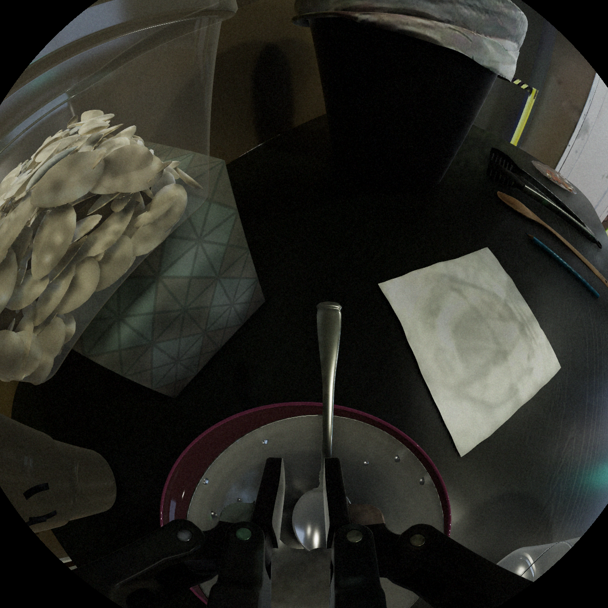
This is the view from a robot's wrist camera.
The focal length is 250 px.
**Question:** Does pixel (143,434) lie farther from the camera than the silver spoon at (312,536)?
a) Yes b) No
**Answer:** a) Yes

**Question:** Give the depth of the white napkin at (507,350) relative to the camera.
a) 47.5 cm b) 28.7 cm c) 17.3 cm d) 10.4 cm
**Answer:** c) 17.3 cm

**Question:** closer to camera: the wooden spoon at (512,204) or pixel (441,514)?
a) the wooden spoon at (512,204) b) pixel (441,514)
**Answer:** b) pixel (441,514)

